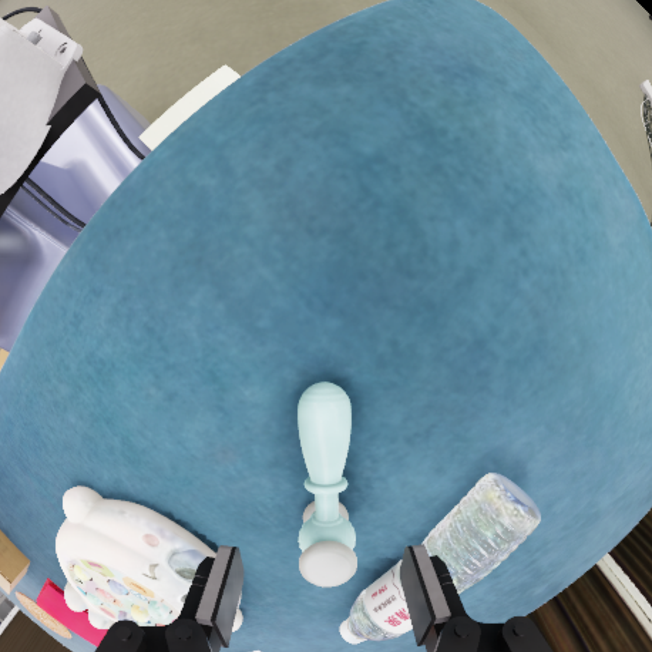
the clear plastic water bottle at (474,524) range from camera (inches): 7.0
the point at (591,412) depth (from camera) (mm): 214
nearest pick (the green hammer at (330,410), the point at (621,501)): green hammer at (330,410)
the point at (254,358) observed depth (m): 0.201
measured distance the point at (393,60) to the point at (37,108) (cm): 27.0
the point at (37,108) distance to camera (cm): 13.3
